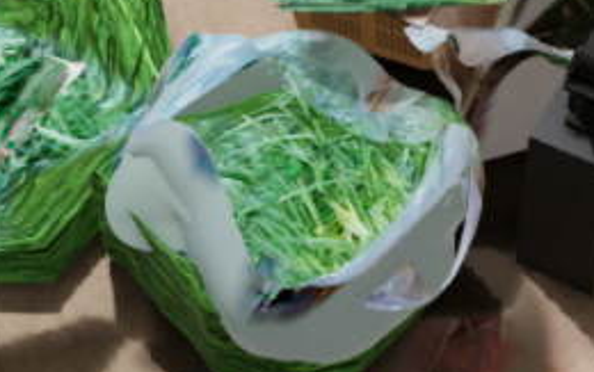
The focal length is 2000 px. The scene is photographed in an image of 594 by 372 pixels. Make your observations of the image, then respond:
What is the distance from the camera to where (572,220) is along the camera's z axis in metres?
3.138

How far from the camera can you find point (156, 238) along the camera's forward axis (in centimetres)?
311.0

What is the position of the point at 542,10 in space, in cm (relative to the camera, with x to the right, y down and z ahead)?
(42.9, -30.8, 352.8)

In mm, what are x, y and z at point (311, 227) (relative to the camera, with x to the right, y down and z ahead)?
(23, 64, 3105)

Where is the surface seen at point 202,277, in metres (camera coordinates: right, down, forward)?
(-0.145, 0.140, 3.053)

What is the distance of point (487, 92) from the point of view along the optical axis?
3.461 metres

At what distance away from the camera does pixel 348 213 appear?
121.29 inches

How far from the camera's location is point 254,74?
3.259m

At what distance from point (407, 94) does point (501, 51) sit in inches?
6.42

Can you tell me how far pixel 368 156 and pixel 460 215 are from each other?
170 millimetres

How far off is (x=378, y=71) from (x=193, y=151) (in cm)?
34.8

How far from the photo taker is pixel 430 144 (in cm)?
315.9

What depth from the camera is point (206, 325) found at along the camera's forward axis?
3.100m

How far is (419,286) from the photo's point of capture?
3.040m

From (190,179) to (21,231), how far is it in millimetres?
377

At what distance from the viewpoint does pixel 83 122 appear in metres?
3.416
